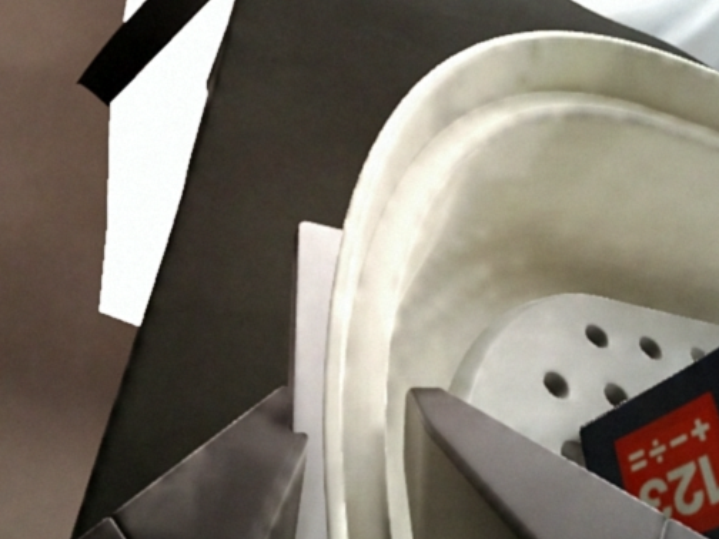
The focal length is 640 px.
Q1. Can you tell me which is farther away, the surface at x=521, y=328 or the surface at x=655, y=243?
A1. Looks like the surface at x=655, y=243.

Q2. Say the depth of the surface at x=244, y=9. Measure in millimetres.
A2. I'd estimate 249 mm.

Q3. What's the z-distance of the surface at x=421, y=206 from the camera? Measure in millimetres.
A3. Somewhere near 102 mm.

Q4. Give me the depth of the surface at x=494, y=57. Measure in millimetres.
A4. 123 mm or so.

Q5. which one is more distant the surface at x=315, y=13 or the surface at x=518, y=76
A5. My answer is the surface at x=315, y=13.

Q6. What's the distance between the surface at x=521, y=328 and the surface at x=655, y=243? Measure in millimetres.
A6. The distance is about 59 mm.

